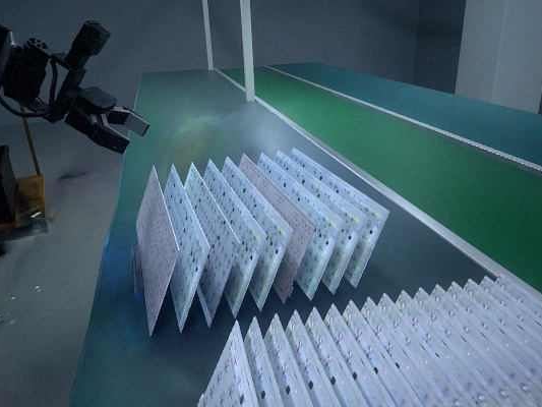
Q1. Is pixel (376, 341) further away from the camera than the white circuit board at (157, 226)? Reply YES or NO.
A1. NO

Q2. Please report how much more distance separates the camera from pixel (464, 273) than from pixel (397, 378). Measure in centimetres.
A2. 36.3 cm

Q3. How far is pixel (146, 253) from where the picture was taken, in centimetres?
A3. 71.2 cm

Q4. Estimate depth: pixel (413, 185). Measure in centimetres.
A4. 110.6 cm

Q5. Can you estimate how far the white circuit board at (157, 226) is from pixel (231, 124), in centimetres?
A5. 115.1 cm

Q6. Is pixel (153, 284) nearer the camera than pixel (231, 124), or is it the reverse?
A6. pixel (153, 284)

